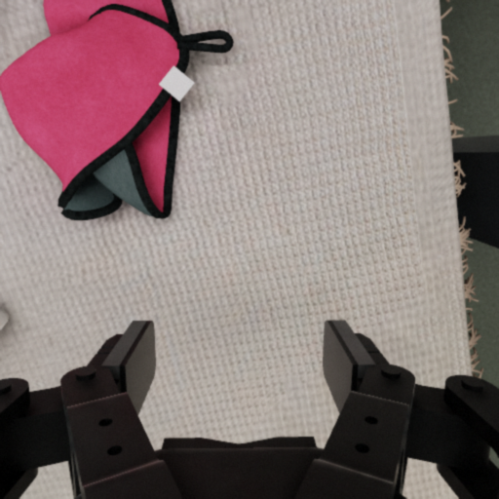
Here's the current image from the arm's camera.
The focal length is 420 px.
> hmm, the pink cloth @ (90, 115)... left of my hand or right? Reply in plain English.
Confirmed: left.
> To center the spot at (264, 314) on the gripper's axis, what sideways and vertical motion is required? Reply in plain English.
The in-plane displacement from the gripper axis to the spot at (264, 314) amounts to 2.4cm to the right and 8.3cm down.
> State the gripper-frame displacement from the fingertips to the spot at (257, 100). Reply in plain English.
1.6cm to the right, 12.0cm up and 24.9cm forward in the gripper frame.
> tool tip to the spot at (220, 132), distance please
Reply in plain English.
Distance is 26.8cm.
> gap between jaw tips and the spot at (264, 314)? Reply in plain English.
Estimated at 26.8cm.
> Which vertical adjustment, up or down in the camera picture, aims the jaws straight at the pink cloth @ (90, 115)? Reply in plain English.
Shift up, then it points at the pink cloth @ (90, 115).
